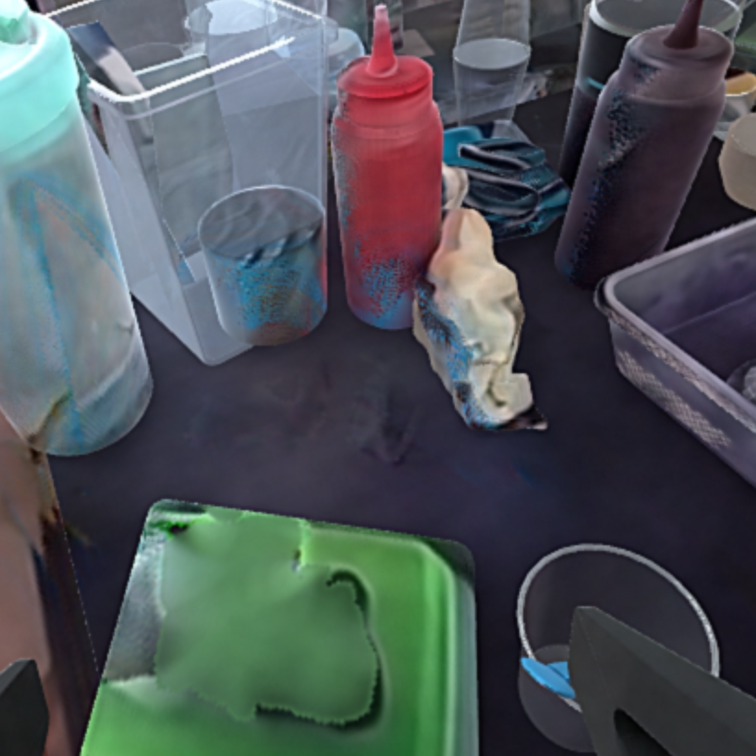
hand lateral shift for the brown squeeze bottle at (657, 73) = 20.4 cm to the right
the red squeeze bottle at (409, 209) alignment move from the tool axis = 7.7 cm to the right / 3.1 cm up
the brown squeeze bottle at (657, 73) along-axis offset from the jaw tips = 29.6 cm
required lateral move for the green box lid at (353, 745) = right
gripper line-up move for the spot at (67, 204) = 10.1 cm to the left / 4.4 cm up
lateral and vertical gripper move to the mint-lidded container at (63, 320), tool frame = 11.2 cm to the left / 1.6 cm down
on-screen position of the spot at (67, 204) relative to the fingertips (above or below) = above
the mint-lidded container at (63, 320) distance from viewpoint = 33.7 cm
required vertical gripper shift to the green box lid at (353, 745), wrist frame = 16.9 cm down
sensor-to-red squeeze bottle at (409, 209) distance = 38.2 cm
